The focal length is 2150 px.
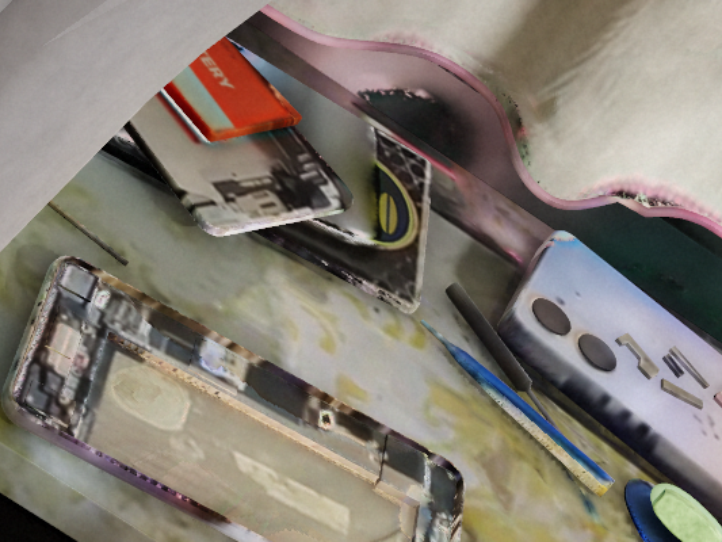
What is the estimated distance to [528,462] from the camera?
75.9cm

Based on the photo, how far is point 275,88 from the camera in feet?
2.685

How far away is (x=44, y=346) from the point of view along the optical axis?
2.149 ft

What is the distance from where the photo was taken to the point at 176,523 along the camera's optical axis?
0.644 meters

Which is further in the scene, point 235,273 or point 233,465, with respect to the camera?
point 235,273

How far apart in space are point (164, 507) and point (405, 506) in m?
0.094

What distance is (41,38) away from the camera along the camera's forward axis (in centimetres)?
30.5

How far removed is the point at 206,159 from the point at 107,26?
1.477 feet

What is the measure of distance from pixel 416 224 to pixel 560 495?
12.1cm

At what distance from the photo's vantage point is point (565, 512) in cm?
75.1

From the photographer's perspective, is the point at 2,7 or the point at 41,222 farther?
the point at 41,222

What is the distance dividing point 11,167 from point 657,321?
1.806ft

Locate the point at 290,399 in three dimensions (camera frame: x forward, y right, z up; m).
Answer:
(0.703, -0.023, -0.042)

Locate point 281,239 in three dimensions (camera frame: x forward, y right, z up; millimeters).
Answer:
(759, -28, 11)

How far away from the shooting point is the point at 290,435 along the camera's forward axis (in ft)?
2.280

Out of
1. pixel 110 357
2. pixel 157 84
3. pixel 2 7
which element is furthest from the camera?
pixel 110 357

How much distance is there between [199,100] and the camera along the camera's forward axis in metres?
0.770
